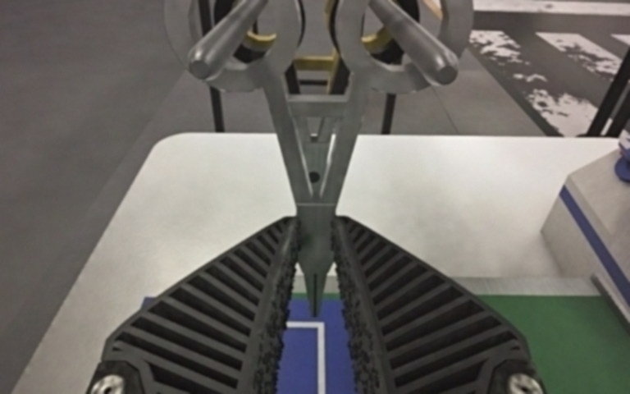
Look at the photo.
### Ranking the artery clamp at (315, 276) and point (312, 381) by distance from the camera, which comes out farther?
Point (312, 381).

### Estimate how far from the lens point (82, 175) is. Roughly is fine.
71 inches.

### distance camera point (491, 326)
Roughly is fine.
3 inches.

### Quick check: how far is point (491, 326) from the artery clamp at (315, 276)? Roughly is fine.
2 inches.

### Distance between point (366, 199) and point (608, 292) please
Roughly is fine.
9 inches.

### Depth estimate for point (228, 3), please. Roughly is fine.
5 inches.

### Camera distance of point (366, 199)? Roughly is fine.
17 inches.

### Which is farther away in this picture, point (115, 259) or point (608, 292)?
Point (115, 259).

